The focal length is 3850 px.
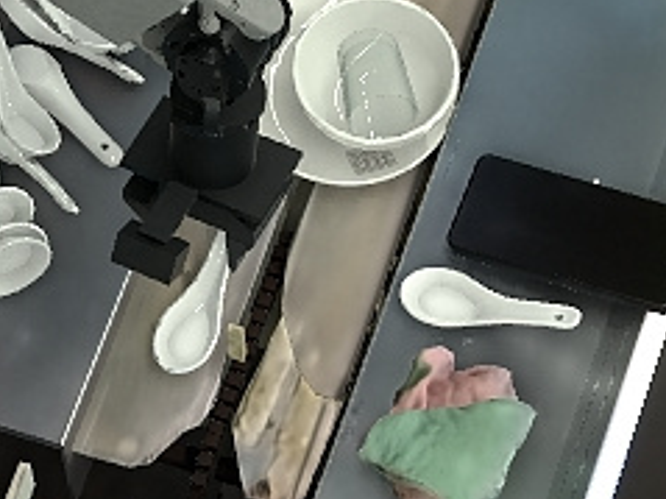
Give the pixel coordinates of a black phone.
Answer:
(581, 241)

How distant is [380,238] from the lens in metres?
2.678

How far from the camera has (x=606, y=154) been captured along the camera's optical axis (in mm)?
2676

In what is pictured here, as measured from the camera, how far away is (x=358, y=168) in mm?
2685

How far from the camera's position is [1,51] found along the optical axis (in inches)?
105.59

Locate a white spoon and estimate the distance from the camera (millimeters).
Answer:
(461, 302), 2624 millimeters

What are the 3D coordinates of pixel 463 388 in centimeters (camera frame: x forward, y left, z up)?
(257.7, -8.7, -9.3)

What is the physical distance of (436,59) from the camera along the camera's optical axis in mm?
2699

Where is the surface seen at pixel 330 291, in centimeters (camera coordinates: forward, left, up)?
(266.1, 0.2, -2.9)

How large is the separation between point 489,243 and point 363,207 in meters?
0.105

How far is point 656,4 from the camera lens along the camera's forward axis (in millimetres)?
2727

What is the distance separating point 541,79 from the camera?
8.862 feet

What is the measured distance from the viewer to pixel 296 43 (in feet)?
8.780
